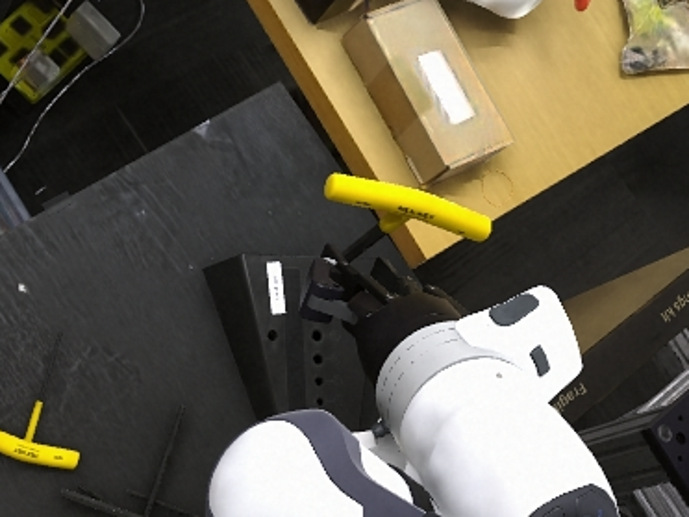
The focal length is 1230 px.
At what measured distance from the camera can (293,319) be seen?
986 mm

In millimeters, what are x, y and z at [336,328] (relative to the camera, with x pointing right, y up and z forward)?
(-7, -58, 1004)

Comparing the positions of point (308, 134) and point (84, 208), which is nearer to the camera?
point (84, 208)

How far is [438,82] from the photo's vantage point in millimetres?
1100

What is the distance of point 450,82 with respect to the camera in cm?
110.8

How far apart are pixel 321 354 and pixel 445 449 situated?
1.064 ft

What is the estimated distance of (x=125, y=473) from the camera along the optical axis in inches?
36.08

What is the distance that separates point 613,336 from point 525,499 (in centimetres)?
69.6

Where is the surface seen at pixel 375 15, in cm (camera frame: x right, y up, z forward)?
(2.7, 21.6, 109.1)

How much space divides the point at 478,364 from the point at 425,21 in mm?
483

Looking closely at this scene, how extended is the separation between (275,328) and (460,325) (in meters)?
0.255

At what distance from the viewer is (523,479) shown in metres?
0.634

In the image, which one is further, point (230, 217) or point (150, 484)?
point (230, 217)

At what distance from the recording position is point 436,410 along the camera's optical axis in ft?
2.321

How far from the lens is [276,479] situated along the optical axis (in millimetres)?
626

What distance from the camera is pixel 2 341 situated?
0.903 metres

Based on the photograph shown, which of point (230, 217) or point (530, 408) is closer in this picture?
point (530, 408)

